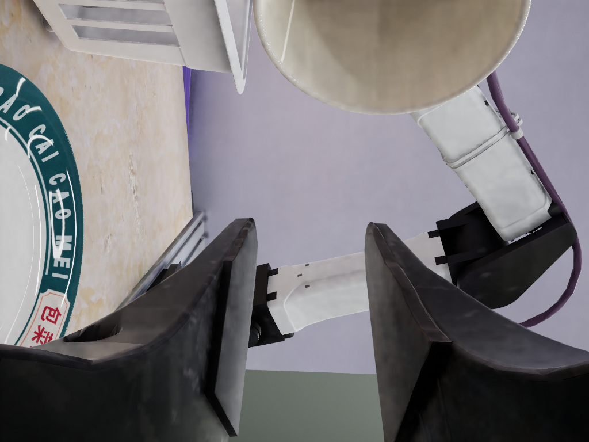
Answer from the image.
Which one is closer to the lens, pixel (259,109) or pixel (477,26), in this image?
Answer:
pixel (477,26)
How far away does pixel (101,281) sit from the point where this was shot (inches)? No need to be exact. Write numbers in words.
Answer:
twenty inches
Compute the norm of the vector from pixel (110,42) to pixel (548,21). Answer in inches. No need to be exact. Write numbers in words.
Answer:
twenty-seven inches
How much farther from the camera is pixel (548,21) than pixel (23,331) (inches)? No need to be exact. Write numbers in words.
Answer:
eighteen inches
For this image, is pixel (482,426) less than 2 inches away from the camera?
Answer:
no
what is distance of pixel (110,42) to the camera
Answer in inches. No need to be exact. Write numbers in words.
Answer:
fifteen inches
